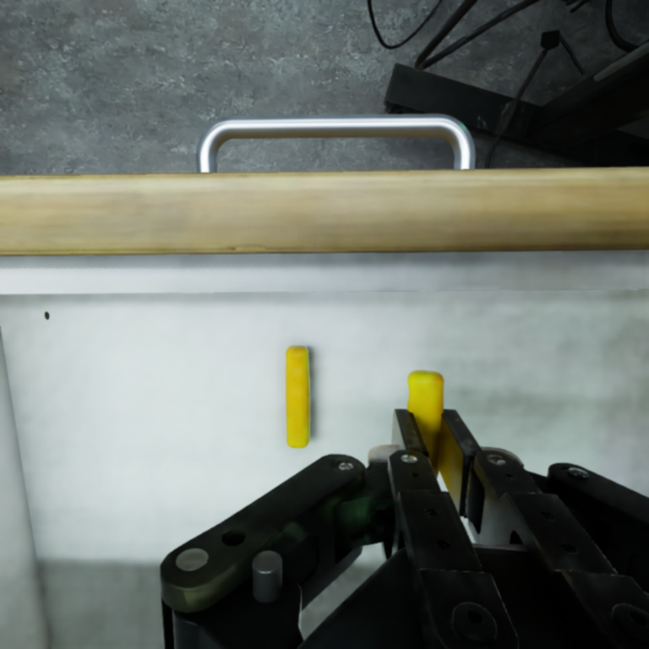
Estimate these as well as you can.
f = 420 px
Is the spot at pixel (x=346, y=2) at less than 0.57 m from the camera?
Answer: Nope.
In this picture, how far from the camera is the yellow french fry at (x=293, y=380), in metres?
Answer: 0.218 m.
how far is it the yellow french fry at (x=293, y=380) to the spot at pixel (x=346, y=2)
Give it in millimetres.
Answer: 906 mm.
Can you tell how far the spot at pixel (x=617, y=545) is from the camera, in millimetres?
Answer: 99 mm.
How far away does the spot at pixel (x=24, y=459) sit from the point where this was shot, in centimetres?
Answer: 24.3 cm.
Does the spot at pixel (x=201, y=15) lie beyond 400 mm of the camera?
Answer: Yep.
